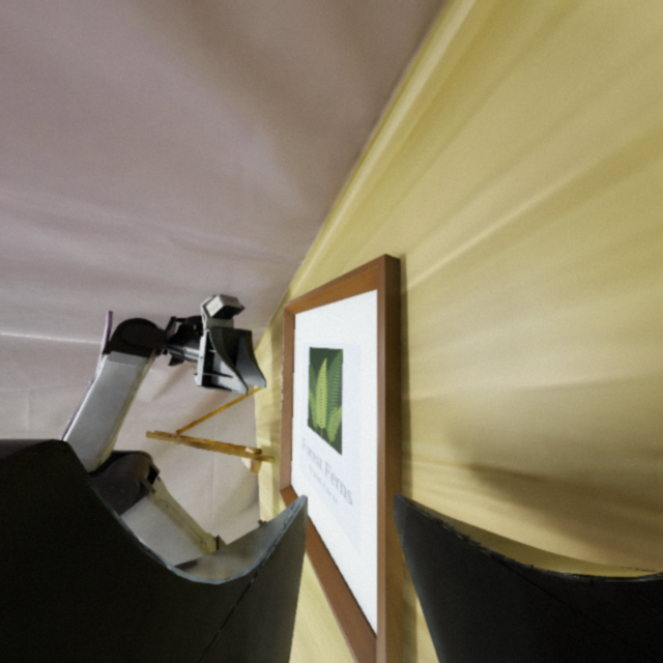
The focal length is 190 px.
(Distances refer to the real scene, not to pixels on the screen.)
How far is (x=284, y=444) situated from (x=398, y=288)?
31.4cm

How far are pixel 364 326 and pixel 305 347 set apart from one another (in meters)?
0.139

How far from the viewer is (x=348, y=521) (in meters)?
0.195

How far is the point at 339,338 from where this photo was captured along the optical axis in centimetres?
22.1

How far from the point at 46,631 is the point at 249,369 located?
1.278 feet

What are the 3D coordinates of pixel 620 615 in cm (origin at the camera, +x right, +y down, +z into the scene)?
(3.4, 3.4, 2.3)

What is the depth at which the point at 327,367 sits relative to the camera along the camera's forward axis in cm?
24.1

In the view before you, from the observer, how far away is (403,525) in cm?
8.1

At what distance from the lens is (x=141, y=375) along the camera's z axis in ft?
1.126

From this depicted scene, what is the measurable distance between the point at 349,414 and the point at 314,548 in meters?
0.178

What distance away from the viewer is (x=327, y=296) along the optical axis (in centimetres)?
22.8

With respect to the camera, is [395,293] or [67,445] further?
[395,293]

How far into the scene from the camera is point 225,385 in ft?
1.056

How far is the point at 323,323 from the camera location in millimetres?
253

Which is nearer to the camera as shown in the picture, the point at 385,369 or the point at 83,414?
the point at 385,369

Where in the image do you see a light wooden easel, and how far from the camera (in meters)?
(250, 454), 0.445 meters

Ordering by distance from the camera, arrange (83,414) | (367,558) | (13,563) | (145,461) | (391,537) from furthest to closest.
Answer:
(145,461), (83,414), (367,558), (391,537), (13,563)

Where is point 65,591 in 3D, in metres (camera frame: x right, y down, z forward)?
(-0.015, 0.014, 0.011)
